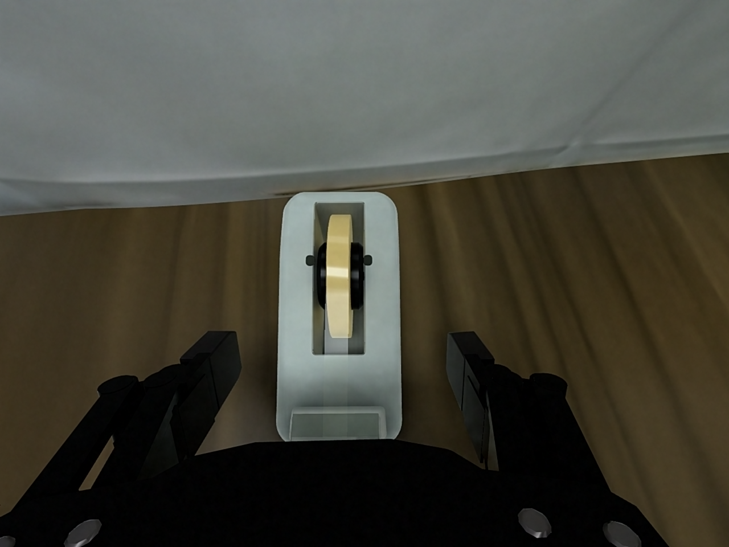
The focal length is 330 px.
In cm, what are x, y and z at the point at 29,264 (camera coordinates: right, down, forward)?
(-19.5, -0.5, 19.4)

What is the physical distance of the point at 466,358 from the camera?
0.092 metres

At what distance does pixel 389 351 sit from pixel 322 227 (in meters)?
0.069

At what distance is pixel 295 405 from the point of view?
0.135 m

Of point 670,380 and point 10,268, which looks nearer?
point 670,380

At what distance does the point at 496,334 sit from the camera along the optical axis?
17.8 cm

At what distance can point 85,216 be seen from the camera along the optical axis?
0.207 metres

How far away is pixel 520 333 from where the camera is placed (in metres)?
0.178

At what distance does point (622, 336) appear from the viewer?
0.584ft

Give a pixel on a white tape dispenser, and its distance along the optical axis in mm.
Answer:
[330, 311], 123 mm

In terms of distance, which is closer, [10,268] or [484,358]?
[484,358]

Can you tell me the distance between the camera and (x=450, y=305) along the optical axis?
0.184 metres

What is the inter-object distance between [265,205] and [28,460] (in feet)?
0.556

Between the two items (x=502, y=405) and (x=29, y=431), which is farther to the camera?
(x=29, y=431)

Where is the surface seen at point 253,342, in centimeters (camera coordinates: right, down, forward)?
(-5.9, 3.6, 17.6)

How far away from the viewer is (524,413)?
8.2 cm

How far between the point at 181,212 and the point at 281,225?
2.52 inches

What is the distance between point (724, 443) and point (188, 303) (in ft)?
0.910
